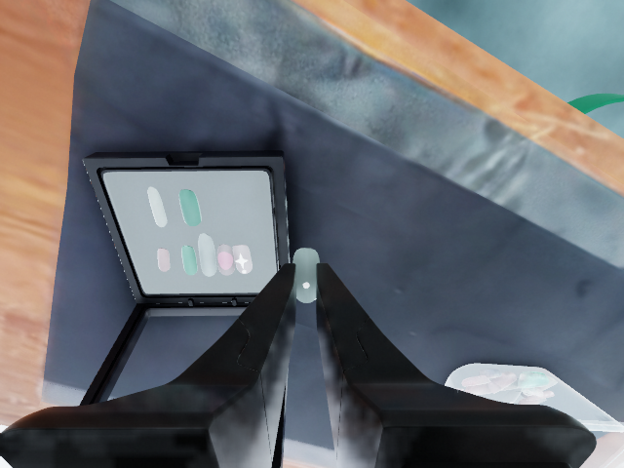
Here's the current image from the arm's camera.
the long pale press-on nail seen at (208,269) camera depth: 7.0 inches
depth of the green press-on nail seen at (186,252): 6.8 inches
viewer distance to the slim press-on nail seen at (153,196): 6.1 inches
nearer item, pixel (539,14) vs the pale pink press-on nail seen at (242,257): the pale pink press-on nail seen at (242,257)
